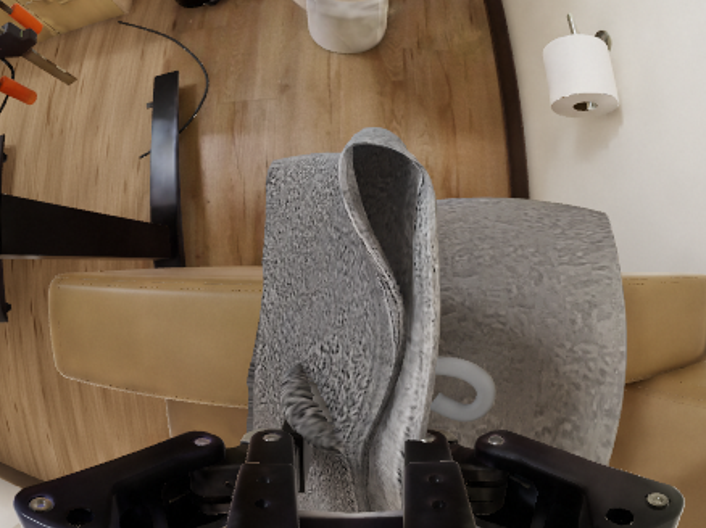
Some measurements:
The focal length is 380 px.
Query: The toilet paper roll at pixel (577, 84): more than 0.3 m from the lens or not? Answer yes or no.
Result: Yes
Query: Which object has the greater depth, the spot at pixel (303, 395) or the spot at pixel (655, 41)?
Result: The spot at pixel (655, 41)
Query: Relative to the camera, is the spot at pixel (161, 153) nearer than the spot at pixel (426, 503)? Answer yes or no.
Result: No
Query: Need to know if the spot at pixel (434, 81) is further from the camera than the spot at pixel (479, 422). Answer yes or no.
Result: Yes
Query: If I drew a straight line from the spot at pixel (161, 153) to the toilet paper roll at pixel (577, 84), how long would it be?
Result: 0.943 m
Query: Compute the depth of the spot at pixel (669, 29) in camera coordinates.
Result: 0.326 m
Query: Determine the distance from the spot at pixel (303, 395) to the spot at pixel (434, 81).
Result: 1.053 m
